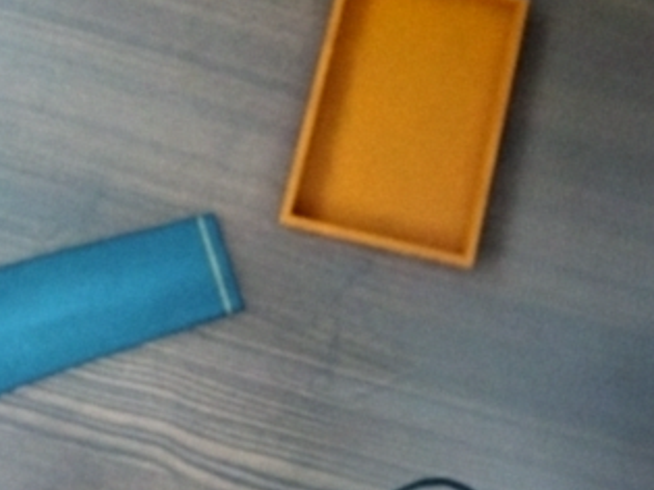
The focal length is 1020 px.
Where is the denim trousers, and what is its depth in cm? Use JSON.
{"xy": [102, 300], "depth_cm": 106.8}
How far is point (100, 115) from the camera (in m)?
1.11
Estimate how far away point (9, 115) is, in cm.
109.8
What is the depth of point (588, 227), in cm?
114.3
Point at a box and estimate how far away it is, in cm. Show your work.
Pixel: (395, 131)
Edges: (313, 87), (499, 134)
Size in pixels = √((499 − 313)² + (134 − 87)²) = 192 px
Actual size ≈ 20.9 cm
Distance = focal length × actual size ÷ size in pixels = 1020 × 20.9 ÷ 192 = 111.0 cm
